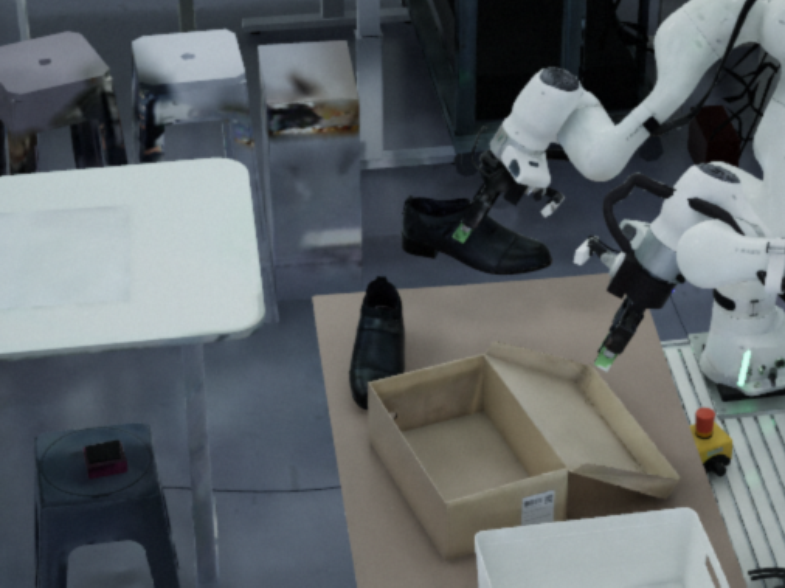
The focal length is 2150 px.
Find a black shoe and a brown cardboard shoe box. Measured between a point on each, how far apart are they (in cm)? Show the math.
Black shoe: pixel (511, 250), depth ≈ 376.2 cm
Brown cardboard shoe box: pixel (452, 449), depth ≈ 355.0 cm
Gap across the image ≈ 33.9 cm
Depth gap = 376.2 - 355.0 = 21.2 cm
Straight-line distance = √(gap across the image² + depth gap²) = √(33.9² + 21.2²) = 40.0 cm
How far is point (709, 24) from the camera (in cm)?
363.1
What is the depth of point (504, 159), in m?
3.670
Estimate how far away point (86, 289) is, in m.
3.878
